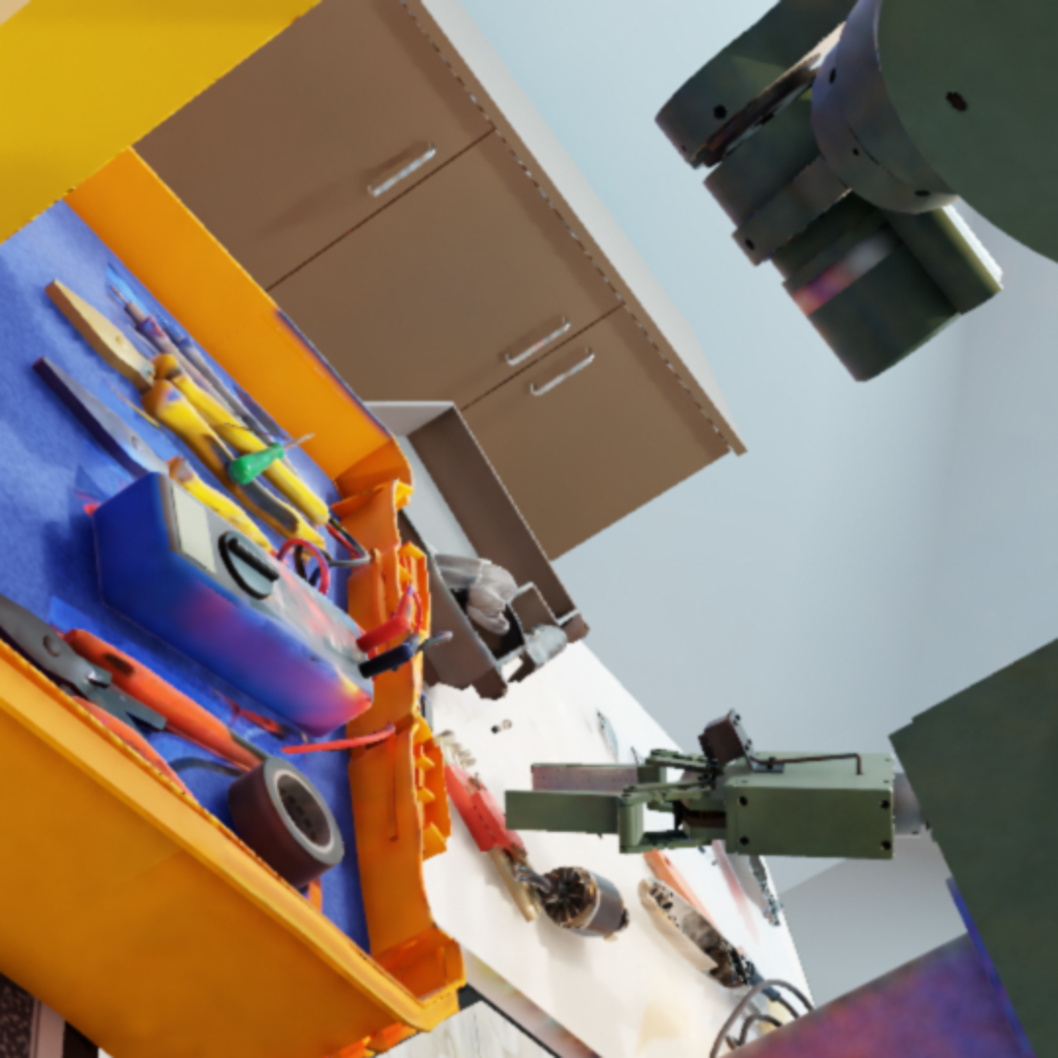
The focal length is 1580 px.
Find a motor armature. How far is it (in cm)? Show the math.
Position in the image: (571, 893)
Edge pixels: (557, 924), (584, 869)
Apparent size = sqrt((584 - 557)^2 + (924 - 869)^2) = 61 px
Real size ≈ 3.9 cm
Depth = focal length * real size / apparent size = 1580 * 3.9 / 61 = 101.0 cm
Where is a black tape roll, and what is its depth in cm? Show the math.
Position in the image: (295, 850)
Edge pixels: (249, 769), (320, 875)
Apparent size = sqrt((320 - 249)^2 + (875 - 769)^2) = 128 px
Real size ≈ 5.2 cm
Depth = focal length * real size / apparent size = 1580 * 5.2 / 128 = 64.2 cm
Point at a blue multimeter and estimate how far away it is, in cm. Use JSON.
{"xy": [207, 565], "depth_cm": 66.3}
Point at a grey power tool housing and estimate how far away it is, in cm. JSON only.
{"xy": [681, 927], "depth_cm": 120.4}
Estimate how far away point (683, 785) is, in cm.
92.0
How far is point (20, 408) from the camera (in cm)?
68.5
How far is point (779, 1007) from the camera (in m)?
1.29
